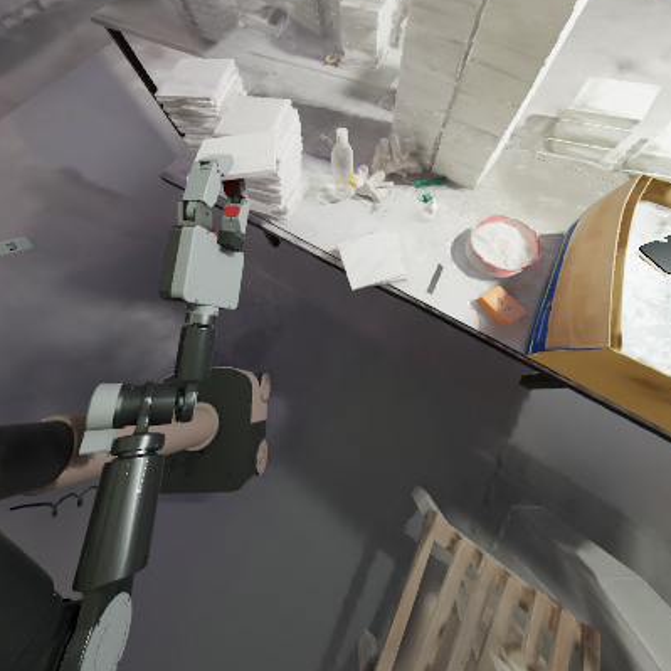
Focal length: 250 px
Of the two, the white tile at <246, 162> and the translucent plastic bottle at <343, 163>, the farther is the translucent plastic bottle.
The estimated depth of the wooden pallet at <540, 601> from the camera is 37.8 inches.
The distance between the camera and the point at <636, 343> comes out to 18.5 inches.
